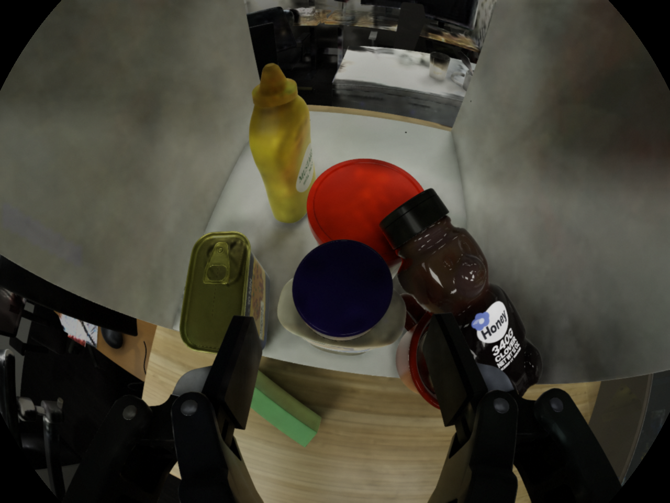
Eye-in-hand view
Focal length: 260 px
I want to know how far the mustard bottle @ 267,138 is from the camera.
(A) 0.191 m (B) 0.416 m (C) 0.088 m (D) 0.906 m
A
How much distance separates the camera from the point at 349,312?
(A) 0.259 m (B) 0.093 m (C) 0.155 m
B
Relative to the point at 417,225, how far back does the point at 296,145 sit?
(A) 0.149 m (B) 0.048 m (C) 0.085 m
C
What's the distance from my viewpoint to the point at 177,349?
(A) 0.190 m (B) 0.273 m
B
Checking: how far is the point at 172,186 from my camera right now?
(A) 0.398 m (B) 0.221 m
B
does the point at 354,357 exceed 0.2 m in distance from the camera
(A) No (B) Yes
B
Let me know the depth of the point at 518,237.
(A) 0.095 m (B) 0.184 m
B
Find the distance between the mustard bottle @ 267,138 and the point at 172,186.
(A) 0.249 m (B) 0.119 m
B
